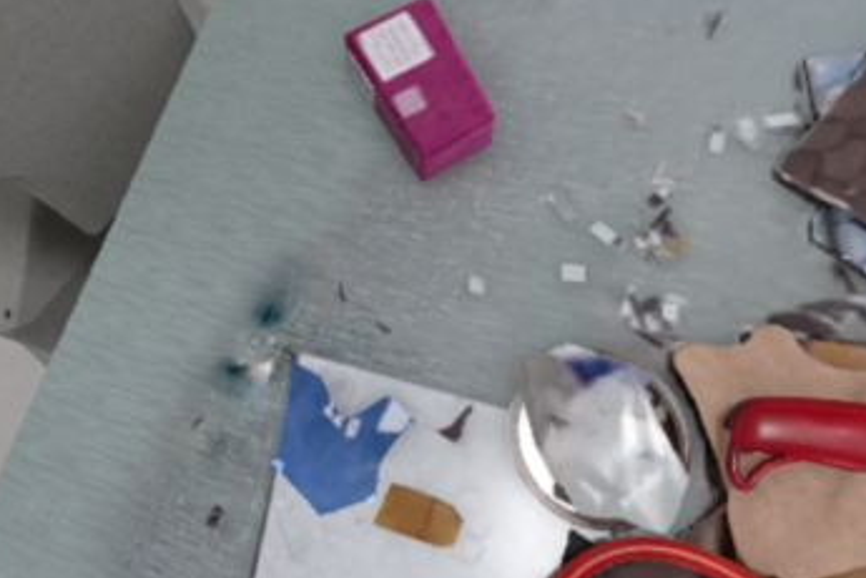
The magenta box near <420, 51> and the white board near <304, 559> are 279 millimeters apart.
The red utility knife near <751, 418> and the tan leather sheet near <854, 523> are 55 millimeters apart.
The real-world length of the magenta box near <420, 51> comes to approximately 98 millimeters.
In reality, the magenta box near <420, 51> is 61 millimeters wide.
